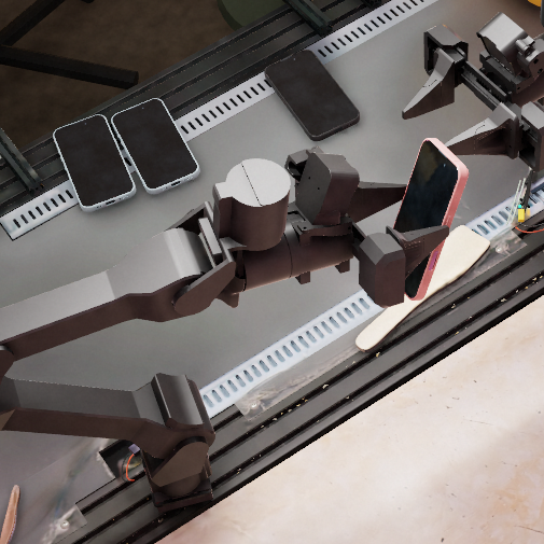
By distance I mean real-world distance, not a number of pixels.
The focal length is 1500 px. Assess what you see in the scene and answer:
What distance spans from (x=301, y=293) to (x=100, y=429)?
389mm

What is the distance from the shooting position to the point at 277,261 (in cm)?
137.1

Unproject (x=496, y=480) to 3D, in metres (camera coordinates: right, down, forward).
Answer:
(0.241, 0.224, 1.614)

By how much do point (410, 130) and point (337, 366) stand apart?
371 millimetres

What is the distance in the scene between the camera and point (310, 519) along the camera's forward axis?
1610 millimetres

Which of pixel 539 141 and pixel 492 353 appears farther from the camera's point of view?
pixel 492 353

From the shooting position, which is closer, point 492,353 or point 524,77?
point 524,77

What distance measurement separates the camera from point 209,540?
1.61 meters

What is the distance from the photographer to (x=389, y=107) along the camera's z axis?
195.7 cm

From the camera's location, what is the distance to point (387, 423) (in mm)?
1671

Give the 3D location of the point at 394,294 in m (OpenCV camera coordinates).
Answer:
(0.111, 0.021, 1.361)

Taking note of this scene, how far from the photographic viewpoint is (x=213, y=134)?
196.1 centimetres

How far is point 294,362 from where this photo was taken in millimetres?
1732

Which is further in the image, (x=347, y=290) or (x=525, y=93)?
(x=347, y=290)

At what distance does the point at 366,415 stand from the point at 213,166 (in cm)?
42.6

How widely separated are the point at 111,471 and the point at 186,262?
41.3 centimetres

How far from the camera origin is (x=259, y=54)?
204.2 cm
